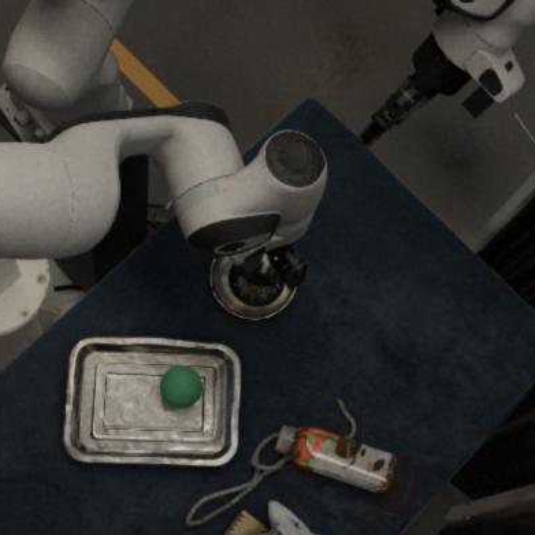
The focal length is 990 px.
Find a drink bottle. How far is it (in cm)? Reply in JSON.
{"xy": [349, 453], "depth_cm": 145.5}
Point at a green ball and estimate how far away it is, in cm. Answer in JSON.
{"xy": [177, 383], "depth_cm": 143.8}
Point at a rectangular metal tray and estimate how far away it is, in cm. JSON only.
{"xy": [95, 433], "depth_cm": 146.2}
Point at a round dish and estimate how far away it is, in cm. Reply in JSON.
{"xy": [241, 309], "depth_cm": 154.6}
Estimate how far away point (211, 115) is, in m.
1.13
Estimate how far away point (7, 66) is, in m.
1.20
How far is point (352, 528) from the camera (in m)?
1.49
